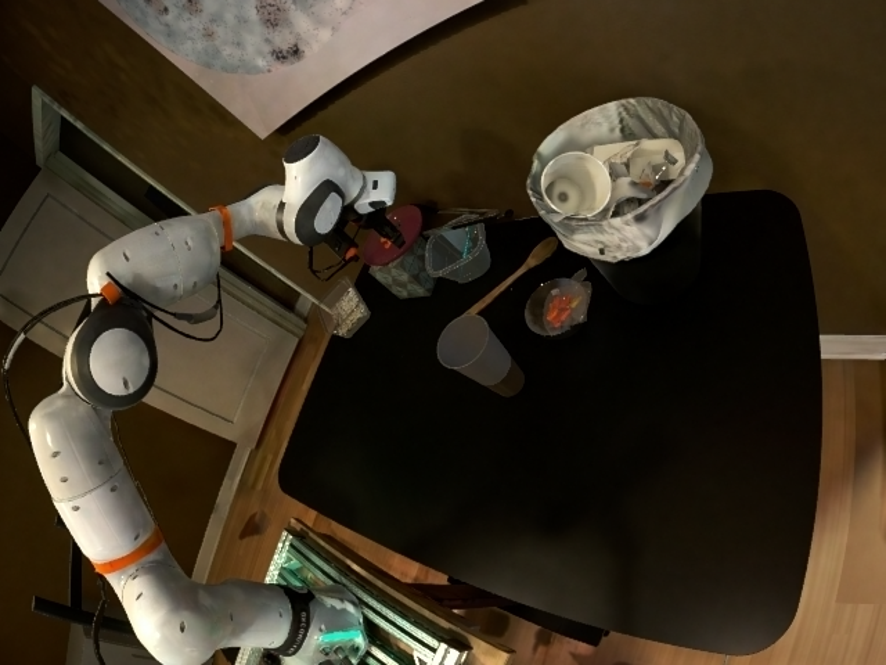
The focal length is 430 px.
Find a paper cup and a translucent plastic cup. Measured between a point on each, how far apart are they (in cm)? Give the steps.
Paper cup: at (582, 173), depth ≈ 54.5 cm
Translucent plastic cup: at (471, 334), depth ≈ 74.2 cm
Gap in the image plane ≈ 26.7 cm
Depth gap = 74.2 - 54.5 = 19.7 cm
Distance = √(gap in the image plane² + depth gap²) = √(26.7² + 19.7²) = 33.2 cm
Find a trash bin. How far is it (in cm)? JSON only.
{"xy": [662, 261], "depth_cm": 56.9}
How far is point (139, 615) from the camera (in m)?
0.327
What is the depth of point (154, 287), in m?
0.424
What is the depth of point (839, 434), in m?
0.832
